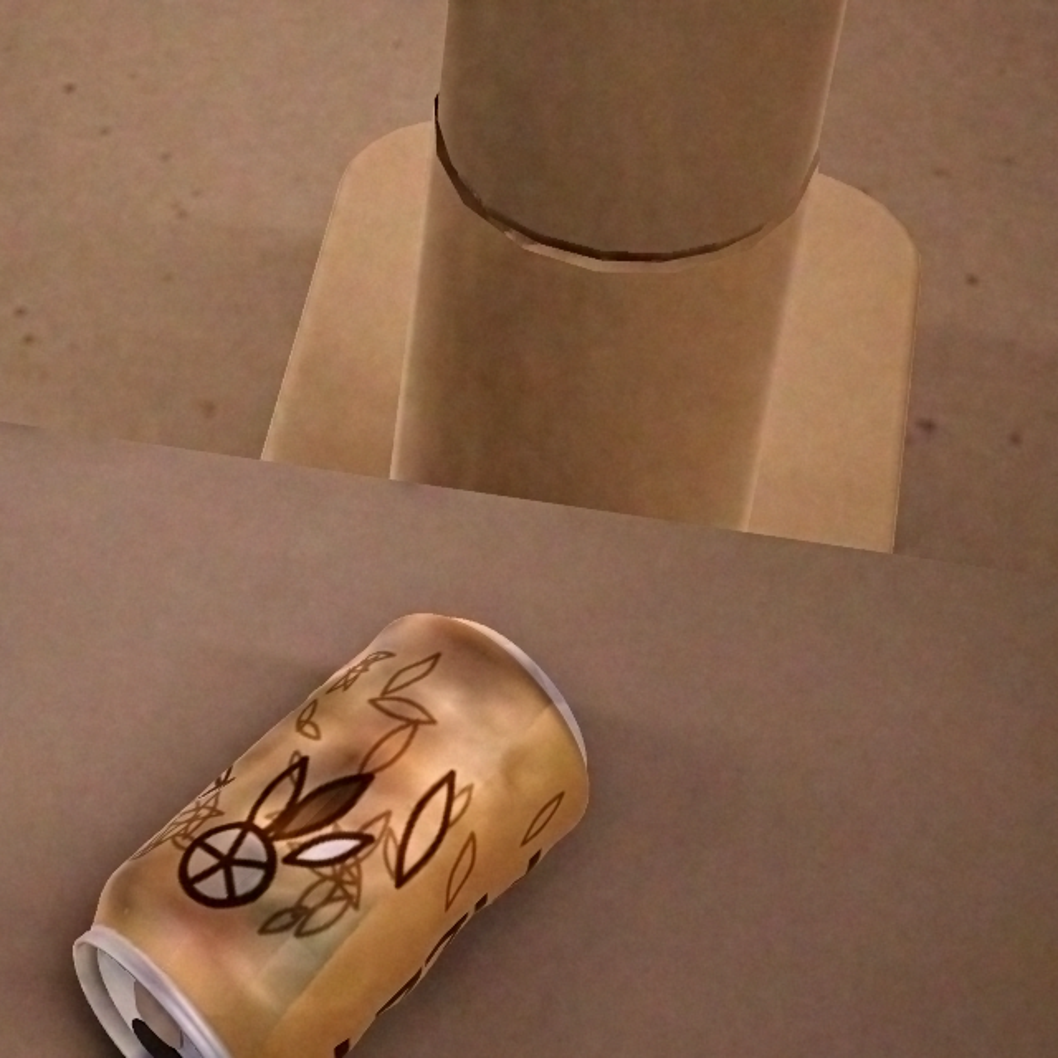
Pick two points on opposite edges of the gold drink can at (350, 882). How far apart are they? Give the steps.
True size: about 6.2 cm
Endpoints: (238, 758), (429, 968)
Size in the image = sqrt((429 - 238)^2 + (968 - 758)^2) = 284 px
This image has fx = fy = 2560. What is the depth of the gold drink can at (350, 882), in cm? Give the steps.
Distance = focal length * true size / size in the image = 2560 * 6.2 / 284 = 55.9 cm
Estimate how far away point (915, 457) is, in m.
1.768
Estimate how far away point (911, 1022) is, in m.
0.587
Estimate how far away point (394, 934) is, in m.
0.547
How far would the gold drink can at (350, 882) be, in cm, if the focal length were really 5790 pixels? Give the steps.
Distance = focal length * true size / size in the image = 5790 * 6.2 / 284 = 126.4 cm
